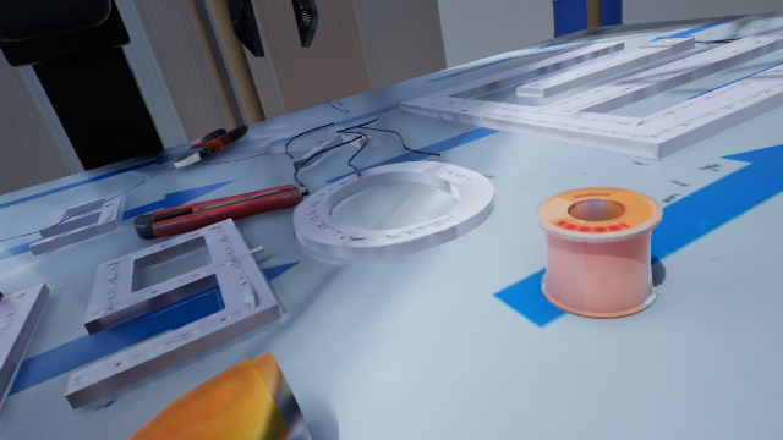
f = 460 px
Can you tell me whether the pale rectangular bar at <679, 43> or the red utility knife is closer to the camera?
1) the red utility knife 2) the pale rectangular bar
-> 1)
